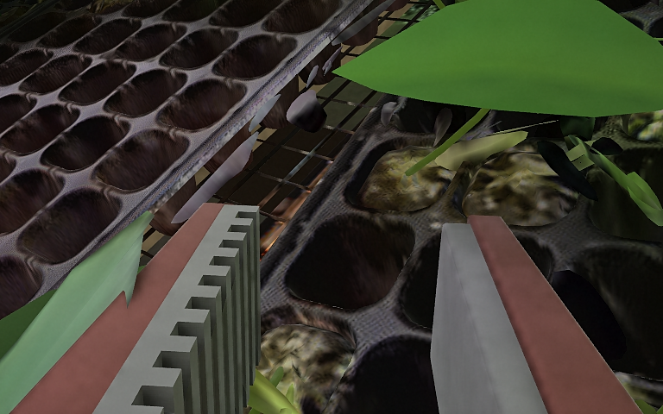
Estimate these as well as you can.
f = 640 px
viewer distance to the seedling at 481,51: 6.8cm
the long greenhouse bench at 328,138 z-depth: 33.3cm
range to the spot at 429,174: 22.5cm
the spot at 312,360 depth from viewpoint: 18.1cm
the spot at 481,221 observed depth: 7.1cm
